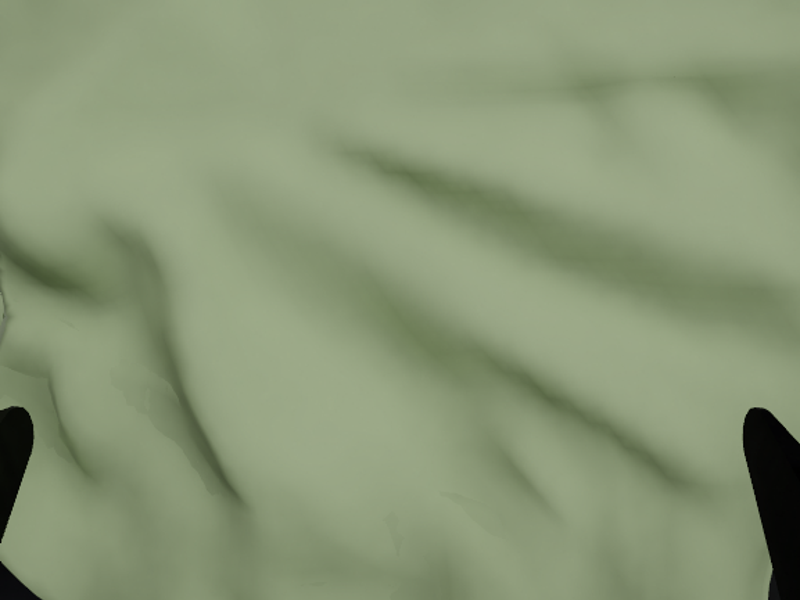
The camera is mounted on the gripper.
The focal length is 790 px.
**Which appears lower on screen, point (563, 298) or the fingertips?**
The fingertips.

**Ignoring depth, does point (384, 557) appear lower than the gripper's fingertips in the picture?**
Yes.

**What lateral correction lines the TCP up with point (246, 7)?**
Left: 4 cm.

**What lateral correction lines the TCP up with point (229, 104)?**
Left: 4 cm.

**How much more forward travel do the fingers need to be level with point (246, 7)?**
11 cm.

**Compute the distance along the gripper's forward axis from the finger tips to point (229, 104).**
9 cm.

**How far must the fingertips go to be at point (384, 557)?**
7 cm.

